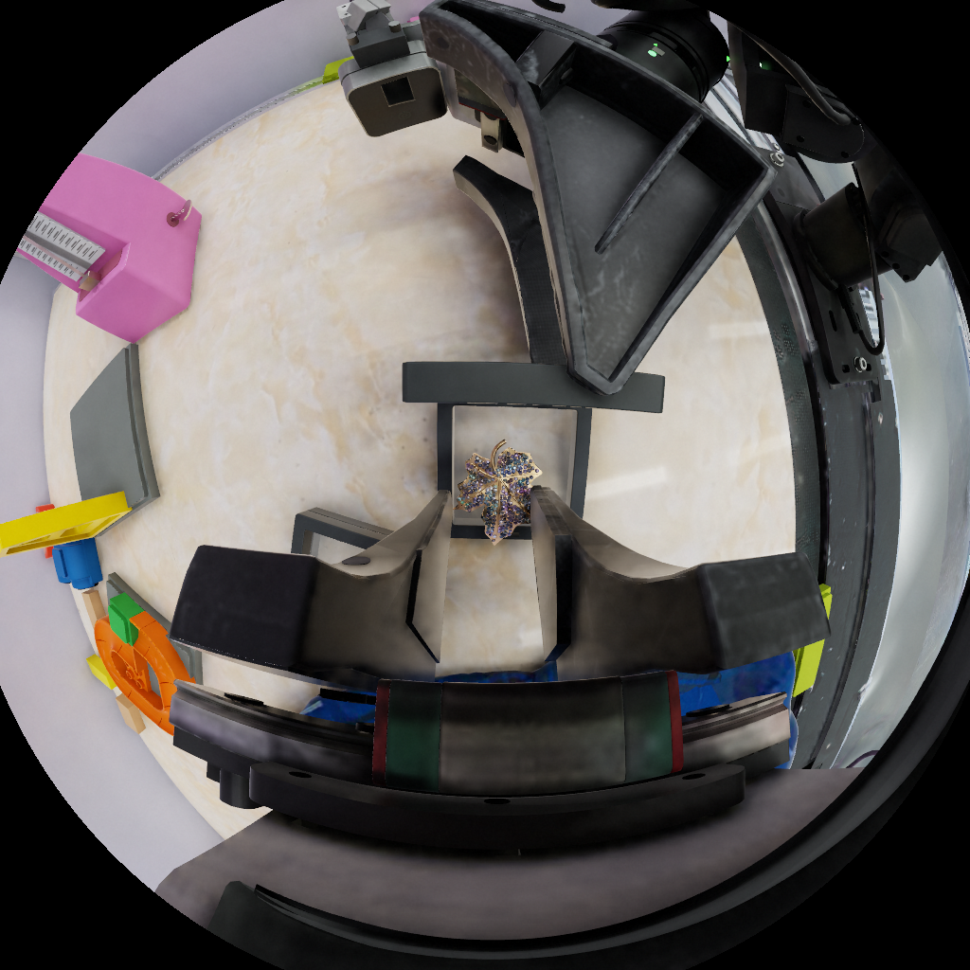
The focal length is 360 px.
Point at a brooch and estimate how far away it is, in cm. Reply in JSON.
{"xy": [502, 489], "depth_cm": 14.6}
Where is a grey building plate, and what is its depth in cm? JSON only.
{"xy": [97, 427], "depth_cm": 17.2}
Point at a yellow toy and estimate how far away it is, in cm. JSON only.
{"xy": [91, 517], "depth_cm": 14.5}
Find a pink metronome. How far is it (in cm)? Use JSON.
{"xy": [152, 249], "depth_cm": 12.7}
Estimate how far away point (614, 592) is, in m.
0.062
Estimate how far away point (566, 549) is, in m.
0.095
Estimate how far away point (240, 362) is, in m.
0.179
